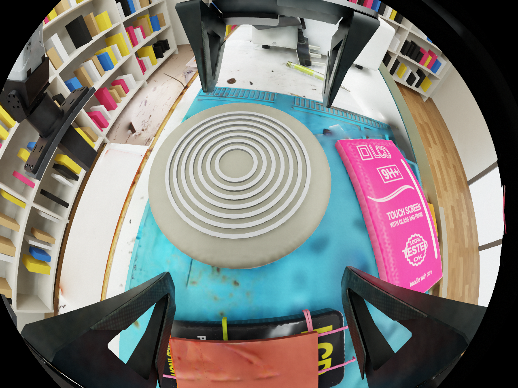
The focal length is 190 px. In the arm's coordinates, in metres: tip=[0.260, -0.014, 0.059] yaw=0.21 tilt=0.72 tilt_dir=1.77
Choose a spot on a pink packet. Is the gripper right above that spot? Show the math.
Pink packet: pixel (390, 219)
Going straight down, the gripper lands at: (256, 279)
Gap right in the picture ≈ 0.124 m
Gap up in the picture ≈ 0.039 m
Picture right, in the arm's axes = (cos(yaw), sin(yaw)) = (cos(0.21), sin(0.21)) = (0.978, 0.208)
Picture up, in the arm's axes = (-sin(yaw), cos(yaw)) = (-0.208, 0.978)
Move = gap right × picture right + gap up × picture up = 0.124 × (0.978, 0.208) + 0.039 × (-0.208, 0.978) = (0.113, 0.064) m
Target = tip + move = (0.260, -0.014) + (0.113, 0.064) = (0.373, 0.050) m
Length of the move = √(0.113² + 0.064²) = 0.130 m
Lined up (within 0.02 m)? 0.130 ≥ 0.02, so no
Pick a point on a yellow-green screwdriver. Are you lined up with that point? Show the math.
Yellow-green screwdriver: pixel (318, 74)
Going straight down, the gripper lands at: (256, 279)
Gap right in the picture ≈ 0.102 m
Gap up in the picture ≈ 0.263 m
Picture right, in the arm's axes = (cos(yaw), sin(yaw)) = (cos(0.21), sin(0.21)) = (0.978, 0.208)
Picture up, in the arm's axes = (-sin(yaw), cos(yaw)) = (-0.208, 0.978)
Move = gap right × picture right + gap up × picture up = 0.102 × (0.978, 0.208) + 0.263 × (-0.208, 0.978) = (0.045, 0.278) m
Target = tip + move = (0.260, -0.014) + (0.045, 0.278) = (0.305, 0.264) m
Length of the move = √(0.045² + 0.278²) = 0.282 m
Lined up (within 0.02 m)? 0.282 ≥ 0.02, so no
